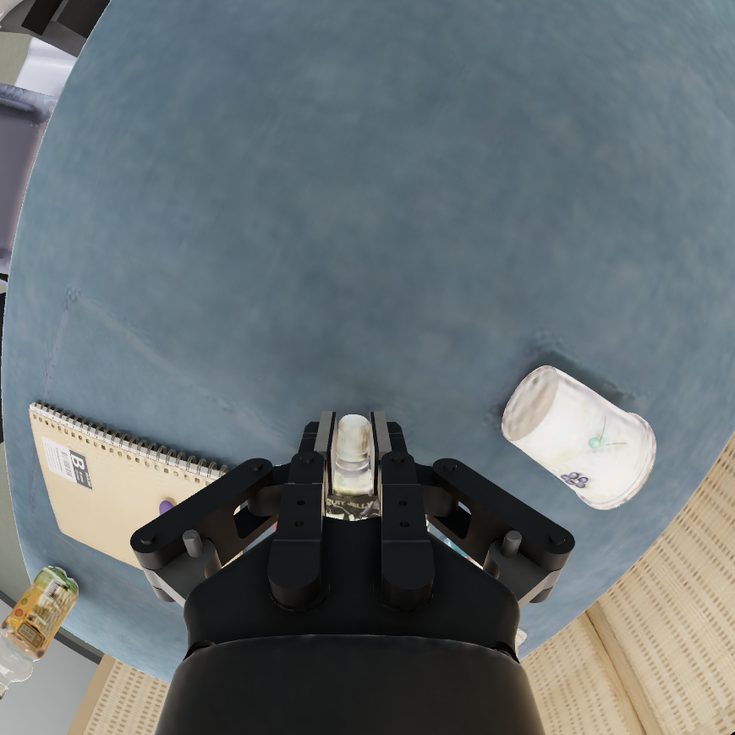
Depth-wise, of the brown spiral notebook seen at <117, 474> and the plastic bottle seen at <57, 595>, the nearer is the brown spiral notebook.
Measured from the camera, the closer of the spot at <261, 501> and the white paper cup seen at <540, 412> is the spot at <261, 501>.
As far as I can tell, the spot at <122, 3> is 5.1 inches from the camera.
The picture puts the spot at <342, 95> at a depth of 6.8 inches.
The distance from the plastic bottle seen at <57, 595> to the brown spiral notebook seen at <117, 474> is 10.9 inches.
